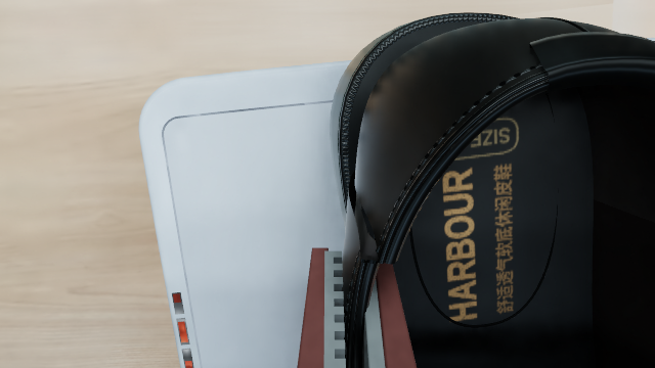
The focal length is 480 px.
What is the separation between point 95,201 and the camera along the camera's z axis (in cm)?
35.9

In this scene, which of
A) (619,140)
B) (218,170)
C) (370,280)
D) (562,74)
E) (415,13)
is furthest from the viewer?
(415,13)

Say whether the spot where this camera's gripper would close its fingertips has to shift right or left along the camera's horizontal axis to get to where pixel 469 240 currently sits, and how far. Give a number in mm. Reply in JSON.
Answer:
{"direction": "right", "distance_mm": 37}

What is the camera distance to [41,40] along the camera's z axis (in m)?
0.328

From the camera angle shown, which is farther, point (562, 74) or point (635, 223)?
point (635, 223)

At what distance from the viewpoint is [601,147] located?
0.433ft

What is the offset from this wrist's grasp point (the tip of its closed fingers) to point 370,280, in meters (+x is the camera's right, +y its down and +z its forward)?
(0.003, -0.004, -0.022)

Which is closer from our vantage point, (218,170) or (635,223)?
(635,223)

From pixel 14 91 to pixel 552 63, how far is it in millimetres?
369

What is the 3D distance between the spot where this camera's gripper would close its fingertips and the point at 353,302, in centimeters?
2.1

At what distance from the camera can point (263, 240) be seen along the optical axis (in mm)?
194

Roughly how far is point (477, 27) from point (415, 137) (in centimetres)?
2.8

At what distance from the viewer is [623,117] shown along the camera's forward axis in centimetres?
11.8

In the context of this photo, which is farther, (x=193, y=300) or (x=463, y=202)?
(x=193, y=300)

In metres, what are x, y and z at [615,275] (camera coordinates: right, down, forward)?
(0.083, 0.026, 0.137)

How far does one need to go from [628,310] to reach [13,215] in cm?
39.2

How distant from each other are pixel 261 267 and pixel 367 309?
0.105 meters

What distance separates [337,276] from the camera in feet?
0.351

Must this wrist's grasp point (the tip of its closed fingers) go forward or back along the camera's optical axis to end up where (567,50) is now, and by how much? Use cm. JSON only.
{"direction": "back", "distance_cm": 4.3}

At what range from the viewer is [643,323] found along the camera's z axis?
0.130 meters

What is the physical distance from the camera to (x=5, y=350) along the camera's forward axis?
386 millimetres

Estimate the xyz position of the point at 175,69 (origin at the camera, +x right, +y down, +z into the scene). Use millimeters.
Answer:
(-108, -82, 337)

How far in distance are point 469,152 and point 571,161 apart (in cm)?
3.1

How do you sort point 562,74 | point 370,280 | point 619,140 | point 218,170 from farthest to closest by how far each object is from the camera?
point 218,170
point 619,140
point 370,280
point 562,74

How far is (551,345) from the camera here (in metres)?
0.155

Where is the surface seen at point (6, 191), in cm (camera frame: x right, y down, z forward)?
(-23.8, 0.6, 35.3)

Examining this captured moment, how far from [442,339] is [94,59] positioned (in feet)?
0.993
